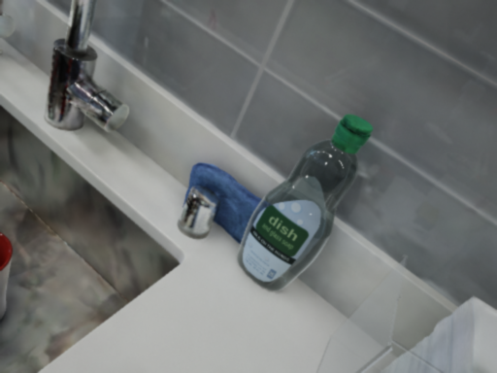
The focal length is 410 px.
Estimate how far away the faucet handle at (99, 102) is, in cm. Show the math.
Real span: about 4.2 cm
Opposite edges: (89, 117), (109, 91)
Span in pixels = sqrt((109 - 89)^2 + (117 - 91)^2) = 33 px
Depth = focal length * real span / span in pixels = 410 * 4.2 / 33 = 52.2 cm
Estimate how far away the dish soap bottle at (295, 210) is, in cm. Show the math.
Real span: about 8.1 cm
Opposite edges: (268, 192), (330, 234)
Span in pixels = sqrt((330 - 268)^2 + (234 - 192)^2) = 75 px
Depth = focal length * real span / span in pixels = 410 * 8.1 / 75 = 44.3 cm
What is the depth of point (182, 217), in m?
0.504
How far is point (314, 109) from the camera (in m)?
0.449
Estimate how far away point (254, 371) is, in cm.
41.0
